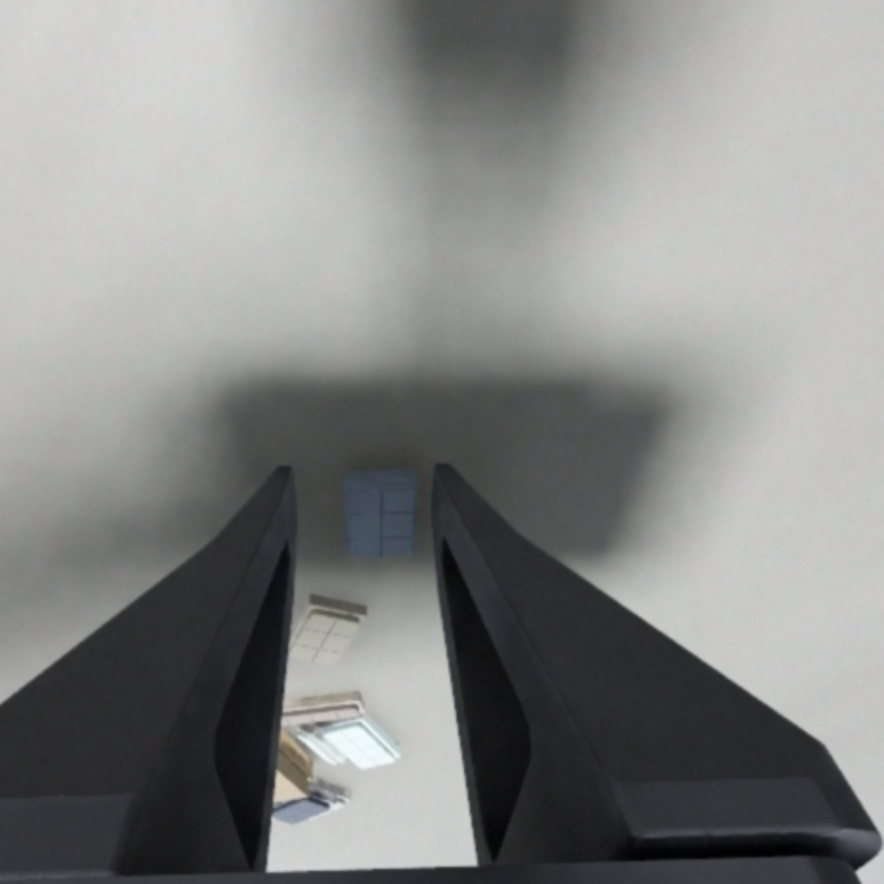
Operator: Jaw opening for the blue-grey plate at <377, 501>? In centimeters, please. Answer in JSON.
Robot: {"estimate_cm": 1.5}
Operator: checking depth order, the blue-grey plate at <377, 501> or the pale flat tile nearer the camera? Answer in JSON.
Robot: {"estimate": "blue-grey plate"}
